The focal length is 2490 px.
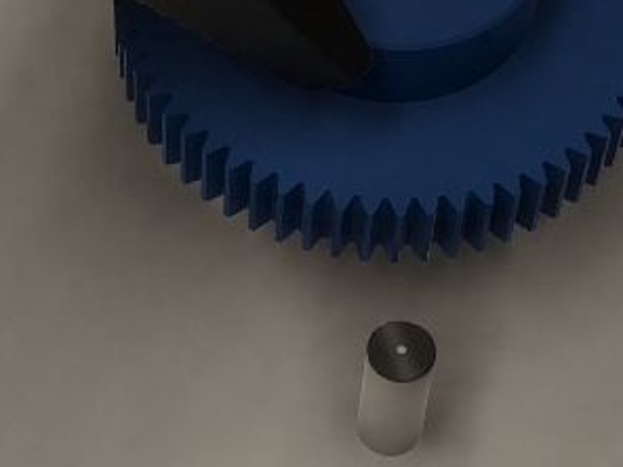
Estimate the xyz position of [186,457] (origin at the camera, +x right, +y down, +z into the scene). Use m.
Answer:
(-0.014, 0.026, 0.286)

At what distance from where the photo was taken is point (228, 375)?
292mm

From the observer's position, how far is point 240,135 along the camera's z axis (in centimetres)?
27.1

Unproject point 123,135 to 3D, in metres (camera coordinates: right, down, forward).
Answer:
(-0.023, -0.012, 0.309)

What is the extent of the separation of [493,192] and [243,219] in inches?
1.69

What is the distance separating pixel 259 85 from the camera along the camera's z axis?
27.4 centimetres

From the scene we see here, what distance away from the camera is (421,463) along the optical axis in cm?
28.7

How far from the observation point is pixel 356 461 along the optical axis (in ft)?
0.94

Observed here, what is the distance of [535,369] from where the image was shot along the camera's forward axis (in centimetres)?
29.4

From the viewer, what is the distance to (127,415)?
0.946 ft

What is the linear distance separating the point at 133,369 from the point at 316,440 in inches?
0.91

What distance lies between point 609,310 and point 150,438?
2.26 inches

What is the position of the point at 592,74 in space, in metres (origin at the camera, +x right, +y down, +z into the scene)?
(0.031, -0.018, 0.277)

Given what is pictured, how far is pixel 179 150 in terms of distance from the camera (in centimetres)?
27.8

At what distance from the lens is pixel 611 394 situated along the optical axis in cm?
29.3
